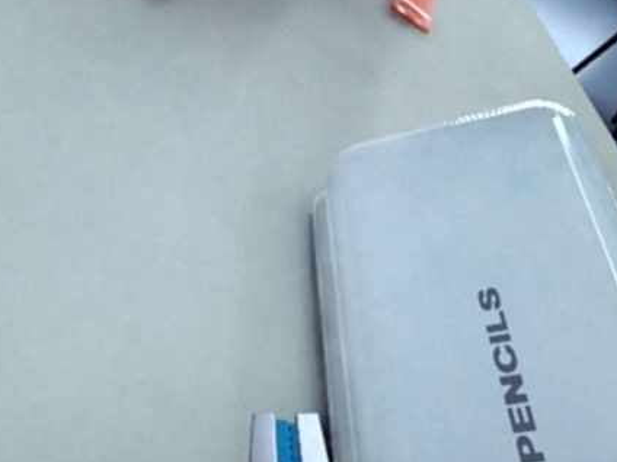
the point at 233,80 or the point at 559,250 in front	The point at 559,250.
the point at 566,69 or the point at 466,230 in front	The point at 466,230.
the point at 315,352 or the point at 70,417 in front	The point at 70,417.
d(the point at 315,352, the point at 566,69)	298 mm.
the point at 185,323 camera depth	217 mm.
